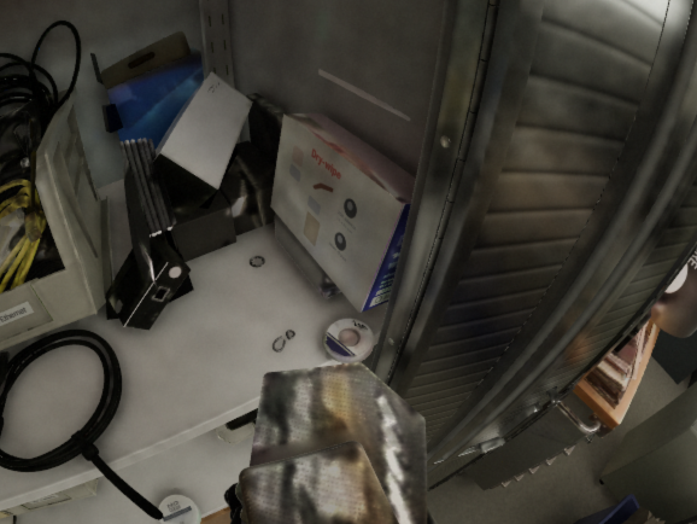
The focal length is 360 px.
what is distance of the white box @ [315, 187] to the camera
Use inches. Roughly is fine. Just the number.
Answer: 11
Check which of the cabinet door @ [590, 95] and pixel [603, 301] is farther from the camera.
Answer: pixel [603, 301]
Need the farther of the storage box @ [82, 221] and pixel [642, 289] from the camera.
Answer: pixel [642, 289]
Camera-to-small round white disc @ [358, 345] range, in inches? Roughly is fine. Just the number.
Answer: 12
